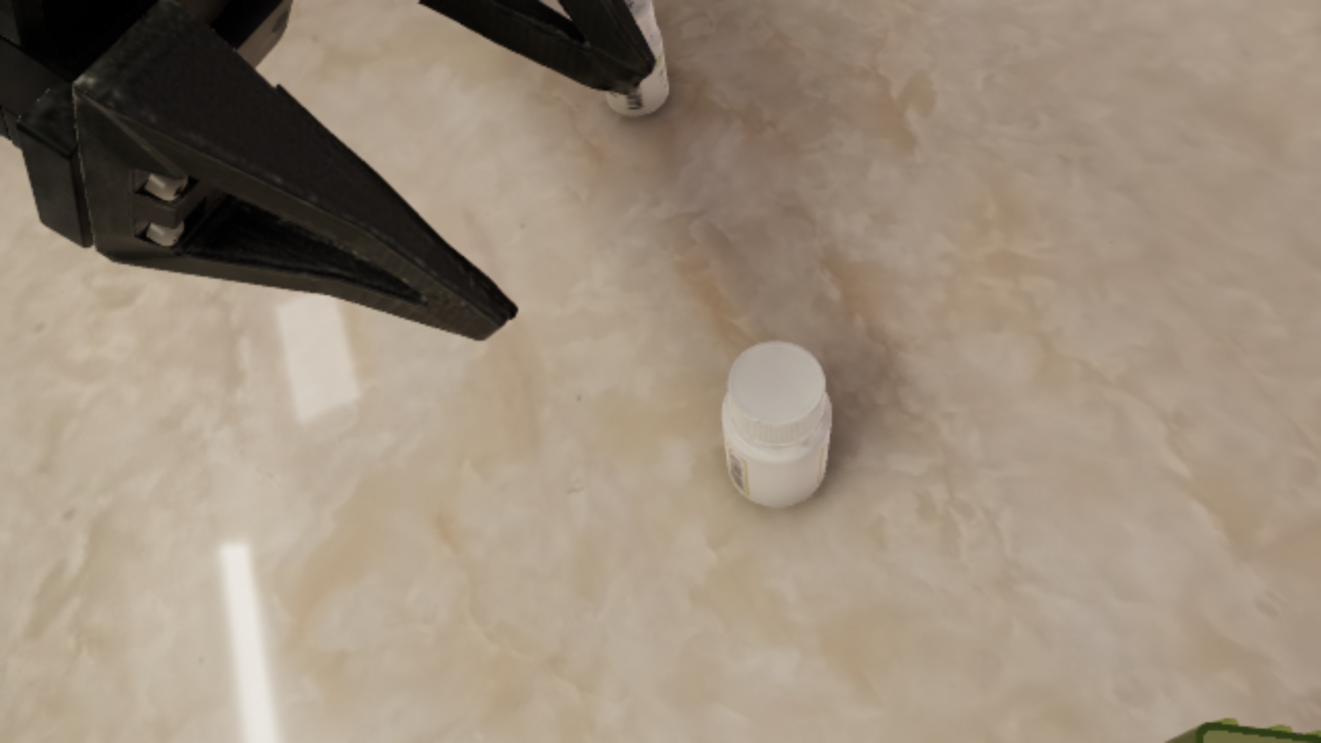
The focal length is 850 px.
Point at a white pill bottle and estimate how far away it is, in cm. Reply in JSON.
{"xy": [779, 469], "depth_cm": 26.1}
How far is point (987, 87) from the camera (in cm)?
37.4
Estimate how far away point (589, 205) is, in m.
0.37
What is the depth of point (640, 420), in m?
0.31
